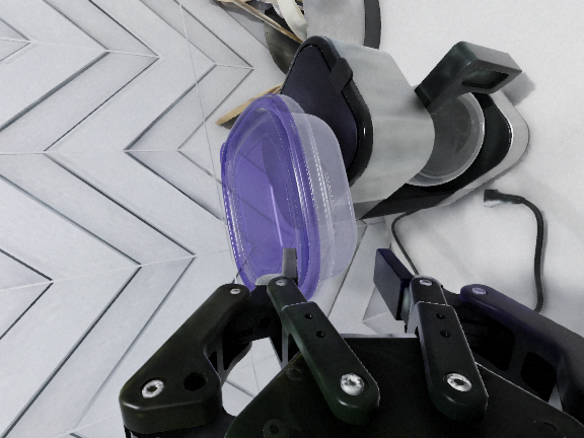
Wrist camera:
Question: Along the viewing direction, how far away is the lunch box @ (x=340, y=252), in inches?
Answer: 8.6

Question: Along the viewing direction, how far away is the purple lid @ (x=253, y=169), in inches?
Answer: 10.7

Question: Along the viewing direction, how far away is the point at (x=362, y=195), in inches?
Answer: 11.0

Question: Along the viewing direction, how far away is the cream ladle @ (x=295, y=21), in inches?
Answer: 16.8

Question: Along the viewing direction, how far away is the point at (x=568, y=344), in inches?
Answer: 3.6

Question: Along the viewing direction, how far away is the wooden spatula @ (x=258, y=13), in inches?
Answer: 14.6

